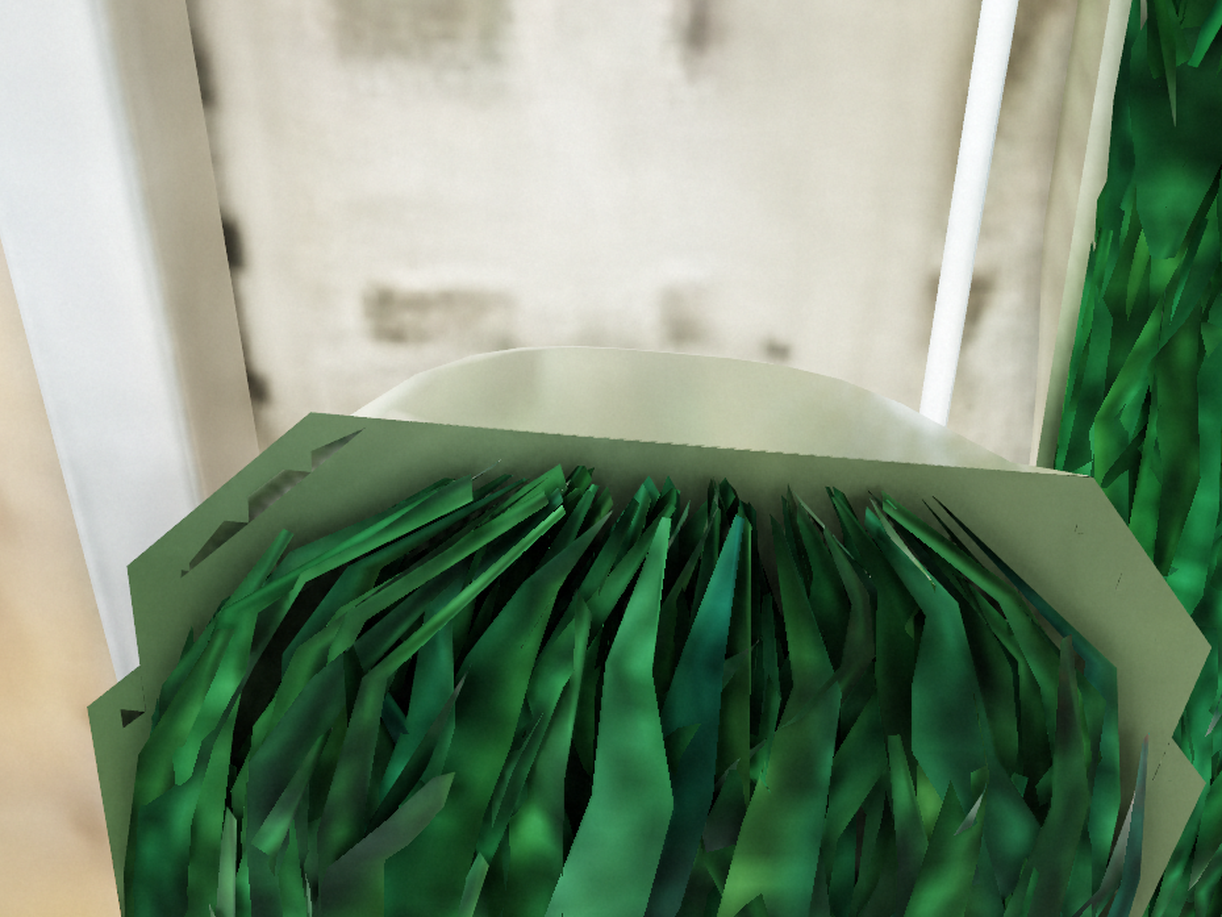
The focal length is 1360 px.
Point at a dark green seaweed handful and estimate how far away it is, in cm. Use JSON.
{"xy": [455, 674], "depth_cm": 6.6}
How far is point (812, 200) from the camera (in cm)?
12.1
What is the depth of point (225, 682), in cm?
6.6
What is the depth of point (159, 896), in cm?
7.6
